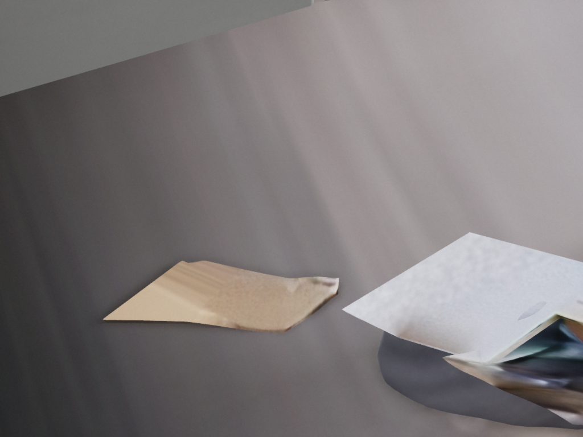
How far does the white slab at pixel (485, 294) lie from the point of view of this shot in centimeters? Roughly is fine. 98 centimeters
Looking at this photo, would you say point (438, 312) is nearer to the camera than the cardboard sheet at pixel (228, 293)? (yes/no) yes
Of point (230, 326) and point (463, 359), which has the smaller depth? point (463, 359)
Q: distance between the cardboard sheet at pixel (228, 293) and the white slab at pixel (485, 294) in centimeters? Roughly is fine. 29 centimeters
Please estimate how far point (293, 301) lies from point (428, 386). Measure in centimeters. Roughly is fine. 16 centimeters
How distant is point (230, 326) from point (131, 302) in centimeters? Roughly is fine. 9 centimeters
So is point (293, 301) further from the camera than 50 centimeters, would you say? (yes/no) yes
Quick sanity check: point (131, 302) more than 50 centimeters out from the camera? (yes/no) yes
